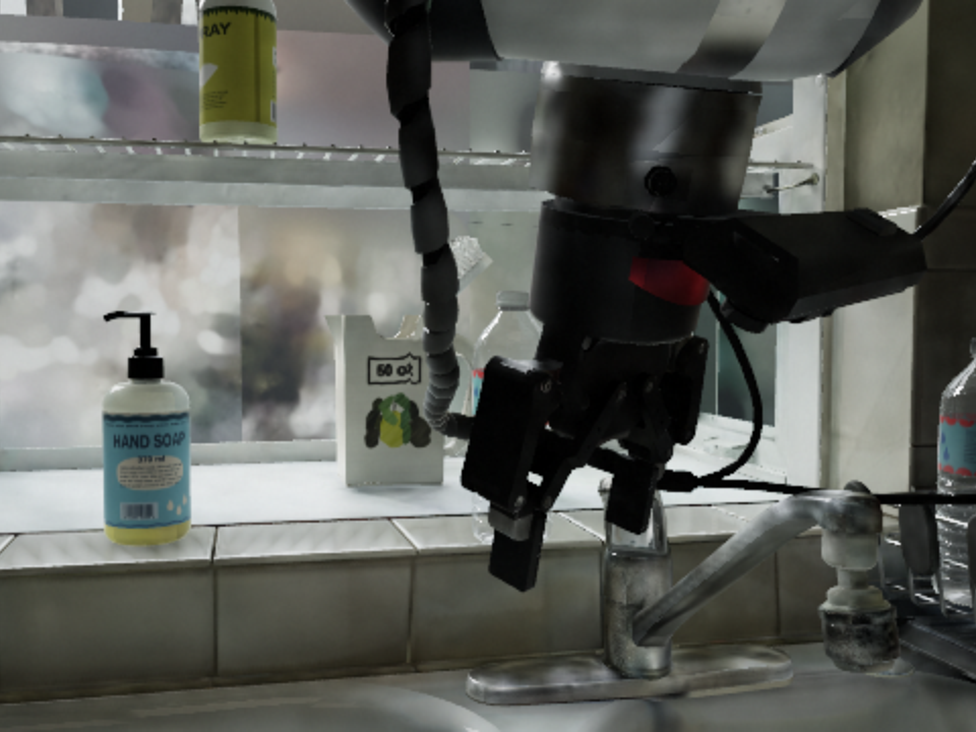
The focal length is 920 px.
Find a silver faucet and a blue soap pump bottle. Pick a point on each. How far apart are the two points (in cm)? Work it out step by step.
Silver faucet: pixel (643, 665), depth ≈ 65.4 cm
Blue soap pump bottle: pixel (161, 505), depth ≈ 71.5 cm
Gap in the image plane ≈ 37.2 cm
Depth gap = 71.5 − 65.4 = 6.1 cm
Distance = √(gap in the image plane² + depth gap²) = √(37.2² + 6.1²) = 37.7 cm
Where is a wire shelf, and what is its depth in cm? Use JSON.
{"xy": [27, 171], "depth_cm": 82.3}
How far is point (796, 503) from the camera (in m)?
0.465
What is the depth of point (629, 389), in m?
0.418
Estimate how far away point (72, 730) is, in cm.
63.0
